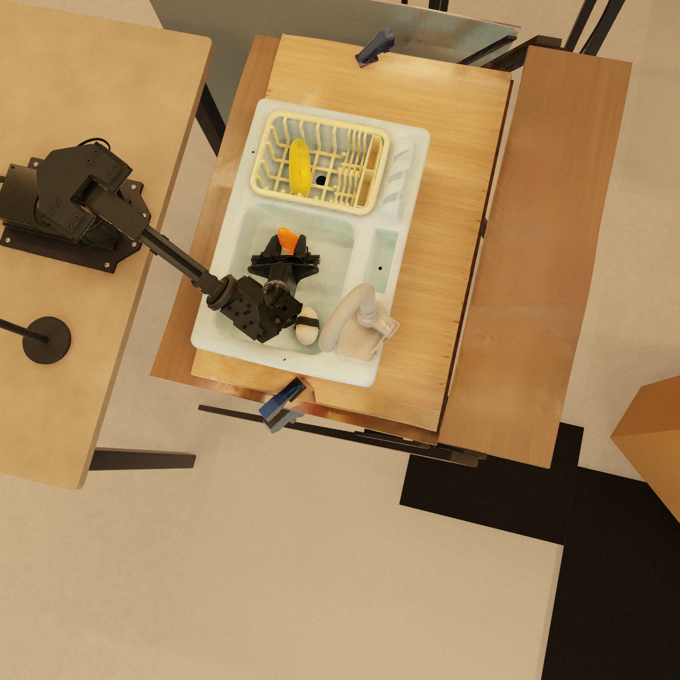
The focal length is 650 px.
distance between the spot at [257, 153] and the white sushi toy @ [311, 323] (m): 0.260
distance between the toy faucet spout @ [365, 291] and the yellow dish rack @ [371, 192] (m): 0.250
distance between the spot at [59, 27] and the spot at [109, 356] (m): 0.596
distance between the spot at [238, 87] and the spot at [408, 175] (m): 0.356
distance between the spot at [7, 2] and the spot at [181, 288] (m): 0.633
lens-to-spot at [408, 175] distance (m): 0.923
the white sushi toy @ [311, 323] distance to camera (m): 0.918
